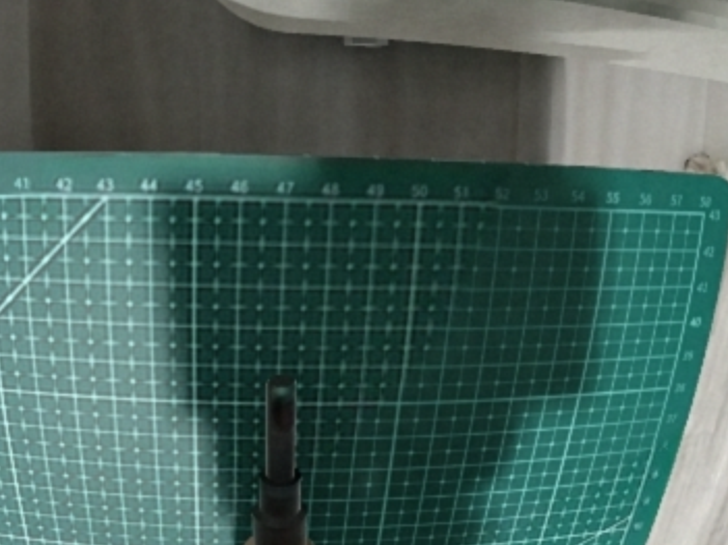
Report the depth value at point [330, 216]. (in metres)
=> approximately 0.145 meters
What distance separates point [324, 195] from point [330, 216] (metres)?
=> approximately 0.005 meters
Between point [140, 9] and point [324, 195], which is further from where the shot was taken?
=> point [140, 9]
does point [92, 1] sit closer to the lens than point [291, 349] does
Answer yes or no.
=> no
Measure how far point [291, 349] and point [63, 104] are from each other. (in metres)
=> approximately 0.284 meters
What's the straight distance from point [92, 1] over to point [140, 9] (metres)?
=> approximately 0.030 meters
